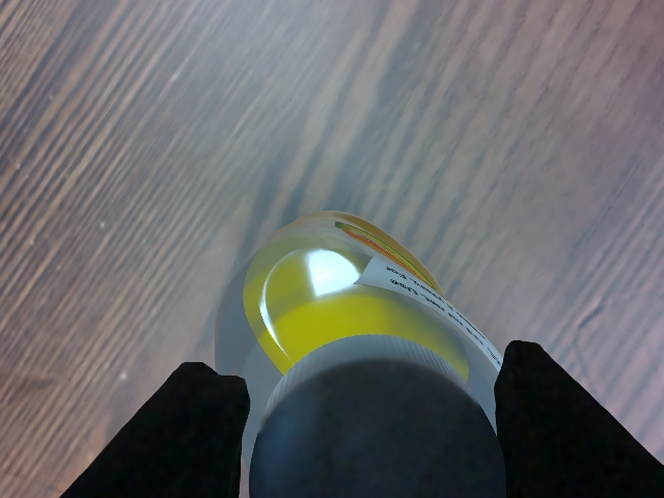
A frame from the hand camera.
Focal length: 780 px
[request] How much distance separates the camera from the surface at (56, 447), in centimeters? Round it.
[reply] It's 29 centimeters away.
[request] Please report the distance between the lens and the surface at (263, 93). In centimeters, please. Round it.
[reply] About 28 centimeters.
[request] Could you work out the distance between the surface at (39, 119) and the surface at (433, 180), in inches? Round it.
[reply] Around 6 inches.
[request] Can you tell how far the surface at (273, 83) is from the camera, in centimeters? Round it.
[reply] 28 centimeters.
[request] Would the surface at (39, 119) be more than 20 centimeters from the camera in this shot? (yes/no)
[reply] yes
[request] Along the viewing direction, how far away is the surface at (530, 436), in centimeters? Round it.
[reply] The depth is 8 centimeters.
